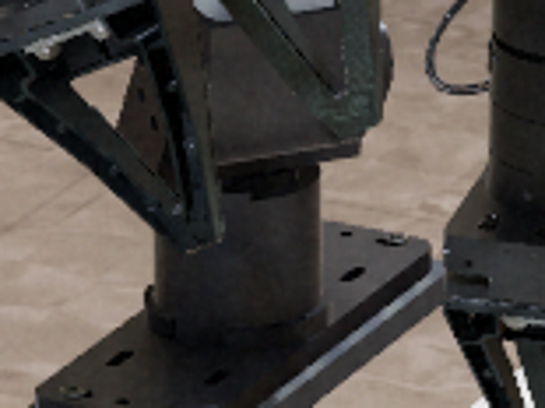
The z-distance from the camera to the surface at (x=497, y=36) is 2.30 m.
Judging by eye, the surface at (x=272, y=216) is 2.58 m from the camera.
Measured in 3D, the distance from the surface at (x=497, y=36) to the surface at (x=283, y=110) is 0.26 m.
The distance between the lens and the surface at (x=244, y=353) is 2.59 m.
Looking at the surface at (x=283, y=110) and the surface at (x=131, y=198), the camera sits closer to the surface at (x=131, y=198).
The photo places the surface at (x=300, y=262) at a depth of 2.59 m.
